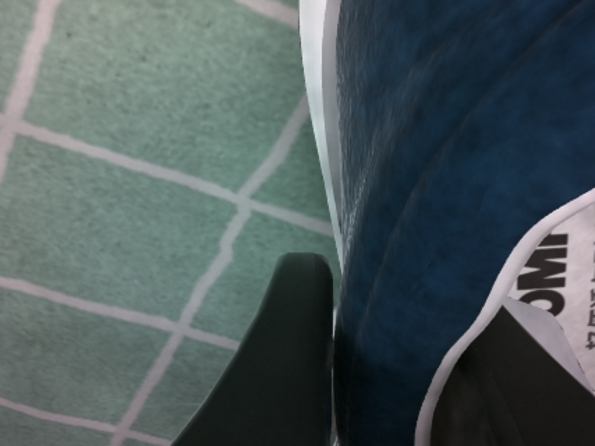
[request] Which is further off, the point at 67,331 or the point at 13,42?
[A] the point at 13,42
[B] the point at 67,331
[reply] B
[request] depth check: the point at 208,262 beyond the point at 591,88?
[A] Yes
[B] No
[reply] A
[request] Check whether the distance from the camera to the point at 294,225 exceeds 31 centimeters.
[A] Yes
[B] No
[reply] B
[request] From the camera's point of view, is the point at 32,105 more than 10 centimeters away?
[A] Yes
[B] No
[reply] A
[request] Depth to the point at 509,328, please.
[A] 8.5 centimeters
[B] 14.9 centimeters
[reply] A
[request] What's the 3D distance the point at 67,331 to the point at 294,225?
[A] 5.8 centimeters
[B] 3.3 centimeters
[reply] A
